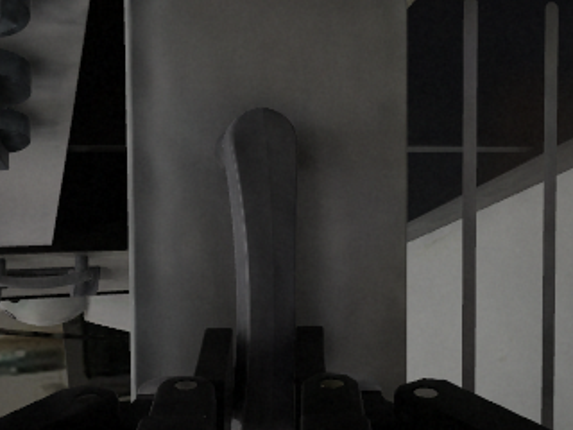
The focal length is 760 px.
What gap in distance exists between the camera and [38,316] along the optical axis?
1.11 meters

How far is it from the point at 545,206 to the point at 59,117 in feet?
0.89

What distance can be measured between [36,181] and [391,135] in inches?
14.40

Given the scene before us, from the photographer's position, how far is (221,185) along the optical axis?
0.21 metres

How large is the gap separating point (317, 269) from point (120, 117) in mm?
292

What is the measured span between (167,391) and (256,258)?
4.5 centimetres

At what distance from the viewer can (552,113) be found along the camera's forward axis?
0.841ft

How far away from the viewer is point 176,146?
20.6cm

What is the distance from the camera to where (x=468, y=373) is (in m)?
0.25

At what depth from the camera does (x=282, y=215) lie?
187 millimetres

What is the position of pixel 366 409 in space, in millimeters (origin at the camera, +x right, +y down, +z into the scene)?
(16, 39, 153)

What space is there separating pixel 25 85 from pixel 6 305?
2.758ft

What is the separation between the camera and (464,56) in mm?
244

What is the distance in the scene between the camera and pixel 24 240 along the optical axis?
0.70 meters

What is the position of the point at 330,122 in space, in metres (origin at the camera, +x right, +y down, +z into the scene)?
(0.013, -0.027, 0.221)

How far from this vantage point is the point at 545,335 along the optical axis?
0.852 feet

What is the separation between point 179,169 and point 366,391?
0.268 ft

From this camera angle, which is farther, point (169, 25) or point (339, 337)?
point (339, 337)

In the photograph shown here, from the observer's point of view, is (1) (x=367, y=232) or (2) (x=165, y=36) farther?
(1) (x=367, y=232)

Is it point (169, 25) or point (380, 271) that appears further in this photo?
point (380, 271)

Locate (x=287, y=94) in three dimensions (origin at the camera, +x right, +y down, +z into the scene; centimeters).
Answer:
(0.0, -3.5, 21.6)
